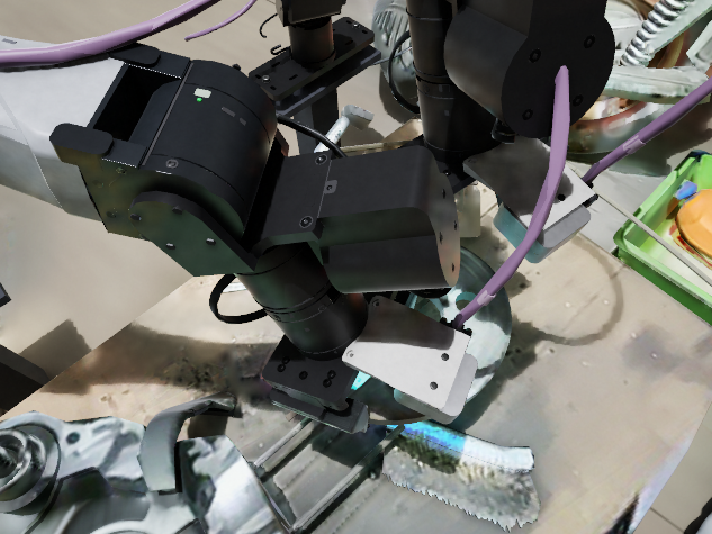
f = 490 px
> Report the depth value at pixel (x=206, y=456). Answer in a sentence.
The depth of pixel (x=206, y=456) is 380 millimetres.
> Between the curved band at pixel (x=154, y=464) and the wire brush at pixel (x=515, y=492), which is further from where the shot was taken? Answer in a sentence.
Given the wire brush at pixel (x=515, y=492) and the curved band at pixel (x=154, y=464), the farther one from the lens is the wire brush.
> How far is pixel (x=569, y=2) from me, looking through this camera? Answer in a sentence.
Pixel (x=569, y=2) has a depth from the camera of 199 millimetres.
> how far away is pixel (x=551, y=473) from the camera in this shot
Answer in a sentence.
In this image, the depth of pixel (x=551, y=473) is roughly 465 millimetres.
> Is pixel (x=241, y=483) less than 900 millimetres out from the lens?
Yes
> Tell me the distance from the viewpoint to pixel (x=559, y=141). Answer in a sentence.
The depth of pixel (x=559, y=141) is 226 millimetres.
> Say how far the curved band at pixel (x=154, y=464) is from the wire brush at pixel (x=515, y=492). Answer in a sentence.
The vector from the curved band at pixel (x=154, y=464) to the wire brush at pixel (x=515, y=492) has a length of 312 millimetres.
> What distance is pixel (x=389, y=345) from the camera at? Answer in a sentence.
In camera coordinates, pixel (x=389, y=345) has a depth of 308 millimetres.
